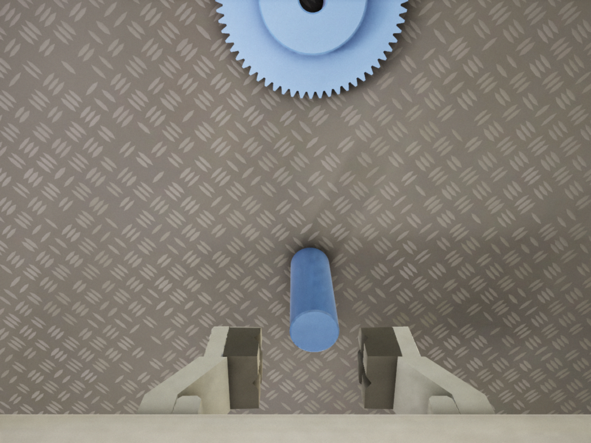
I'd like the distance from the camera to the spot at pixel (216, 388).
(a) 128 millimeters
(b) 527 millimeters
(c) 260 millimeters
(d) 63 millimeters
(a)
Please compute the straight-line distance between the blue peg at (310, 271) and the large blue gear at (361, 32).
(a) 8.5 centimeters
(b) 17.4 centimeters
(a)
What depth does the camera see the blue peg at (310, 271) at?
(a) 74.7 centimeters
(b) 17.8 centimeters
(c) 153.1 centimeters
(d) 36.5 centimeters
(b)
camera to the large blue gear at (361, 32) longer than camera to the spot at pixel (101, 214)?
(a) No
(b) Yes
(a)
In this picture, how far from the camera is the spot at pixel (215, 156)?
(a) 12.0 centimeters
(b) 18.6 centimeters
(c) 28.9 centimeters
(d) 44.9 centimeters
(b)
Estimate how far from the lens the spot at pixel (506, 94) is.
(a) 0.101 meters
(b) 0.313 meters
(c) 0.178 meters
(c)
